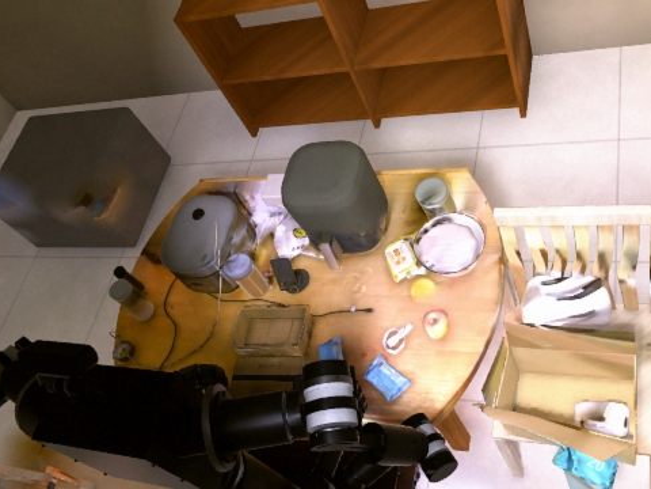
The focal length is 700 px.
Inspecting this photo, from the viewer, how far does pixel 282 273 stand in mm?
2150

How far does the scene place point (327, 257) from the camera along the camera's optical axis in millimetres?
2118

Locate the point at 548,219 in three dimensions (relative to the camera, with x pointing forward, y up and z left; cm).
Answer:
(178.2, 6.4, -57.0)

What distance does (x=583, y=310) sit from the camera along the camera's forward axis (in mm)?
1903

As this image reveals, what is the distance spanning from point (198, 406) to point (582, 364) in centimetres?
111.6

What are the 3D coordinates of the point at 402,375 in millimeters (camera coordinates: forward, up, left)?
(1913, -358, -209)

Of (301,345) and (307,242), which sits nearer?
(301,345)

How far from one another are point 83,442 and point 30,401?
23.0 centimetres

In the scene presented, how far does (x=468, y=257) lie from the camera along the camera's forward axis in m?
1.954

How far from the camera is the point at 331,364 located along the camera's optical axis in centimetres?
133.6

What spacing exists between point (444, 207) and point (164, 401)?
1063 millimetres

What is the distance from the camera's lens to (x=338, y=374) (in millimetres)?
1332

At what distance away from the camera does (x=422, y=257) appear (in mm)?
1996

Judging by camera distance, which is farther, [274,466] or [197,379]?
[274,466]

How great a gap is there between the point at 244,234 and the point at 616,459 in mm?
1274

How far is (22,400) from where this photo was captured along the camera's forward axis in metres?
1.499

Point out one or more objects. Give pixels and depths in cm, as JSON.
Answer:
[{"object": "wooden chair", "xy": [647, 378], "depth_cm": 197.6}, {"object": "dark grey box", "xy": [102, 203], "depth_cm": 343.6}, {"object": "carton", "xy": [604, 367], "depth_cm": 194.9}, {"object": "dark grey appliance", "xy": [349, 203], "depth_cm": 197.7}, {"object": "rice cooker", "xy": [189, 237], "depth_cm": 219.9}]

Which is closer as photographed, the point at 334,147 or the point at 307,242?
the point at 334,147
